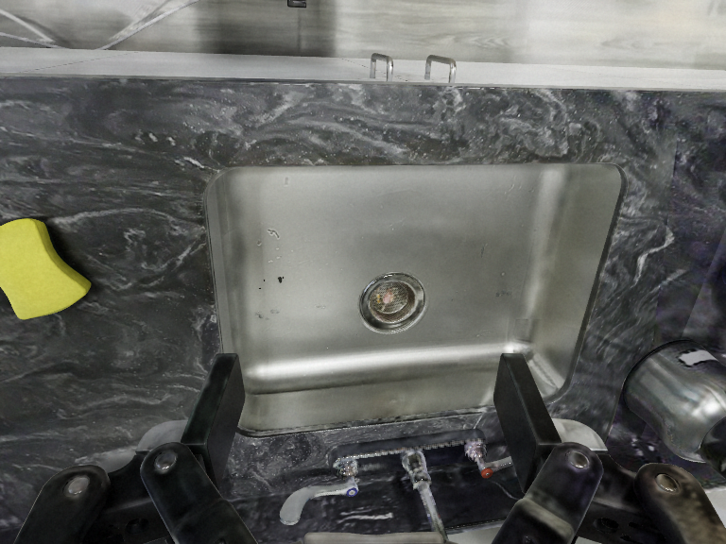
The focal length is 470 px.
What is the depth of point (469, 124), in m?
0.53
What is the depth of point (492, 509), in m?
0.72
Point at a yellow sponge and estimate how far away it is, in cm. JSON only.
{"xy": [25, 288], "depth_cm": 48.9}
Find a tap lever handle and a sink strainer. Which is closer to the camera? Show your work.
Tap lever handle: pixel (290, 518), depth ≈ 61.7 cm
Sink strainer: pixel (409, 298), depth ≈ 81.3 cm
Comparison: 61.7 < 81.3
Closer to the camera: tap lever handle
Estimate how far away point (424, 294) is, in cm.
80.2
